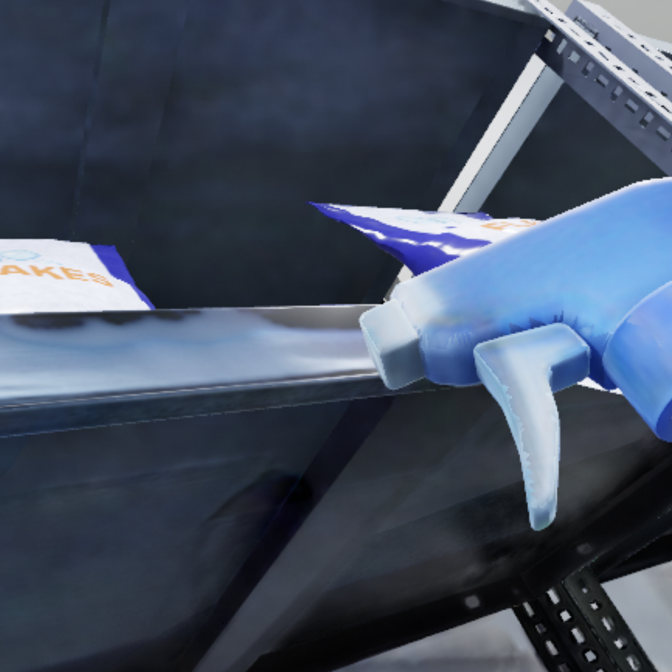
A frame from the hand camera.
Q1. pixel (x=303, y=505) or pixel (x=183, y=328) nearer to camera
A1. Pixel (x=183, y=328).

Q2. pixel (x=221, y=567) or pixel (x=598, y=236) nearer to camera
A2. Pixel (x=598, y=236).

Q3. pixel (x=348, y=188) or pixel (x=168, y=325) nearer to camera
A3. Pixel (x=168, y=325).

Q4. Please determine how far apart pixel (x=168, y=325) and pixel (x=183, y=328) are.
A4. About 0.004 metres.

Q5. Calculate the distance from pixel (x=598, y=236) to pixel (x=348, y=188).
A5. About 0.593 metres.

